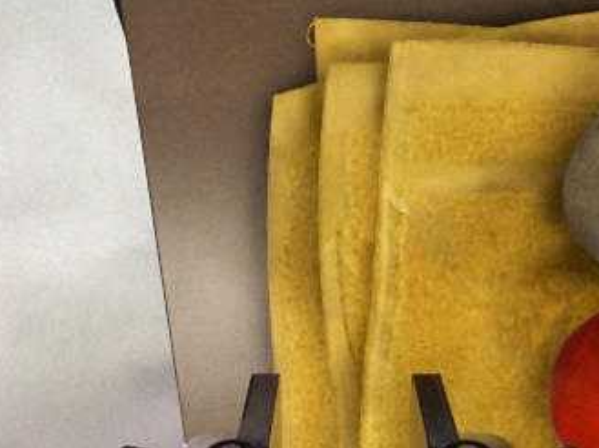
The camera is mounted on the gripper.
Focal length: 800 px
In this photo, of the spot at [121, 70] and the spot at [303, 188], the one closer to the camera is the spot at [303, 188].
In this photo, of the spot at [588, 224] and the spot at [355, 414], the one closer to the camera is the spot at [588, 224].
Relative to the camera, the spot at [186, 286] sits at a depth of 259 millimetres.
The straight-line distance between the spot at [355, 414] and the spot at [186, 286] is 71 millimetres.
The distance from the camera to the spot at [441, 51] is 225 millimetres.
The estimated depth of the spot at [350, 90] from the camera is 234 millimetres.
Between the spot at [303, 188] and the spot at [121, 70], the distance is 722 millimetres.
